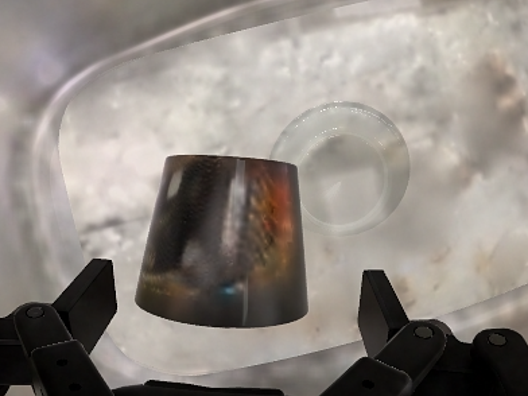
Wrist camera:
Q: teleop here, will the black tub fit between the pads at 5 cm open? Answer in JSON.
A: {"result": false}
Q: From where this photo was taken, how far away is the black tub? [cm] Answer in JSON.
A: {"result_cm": 19.8}
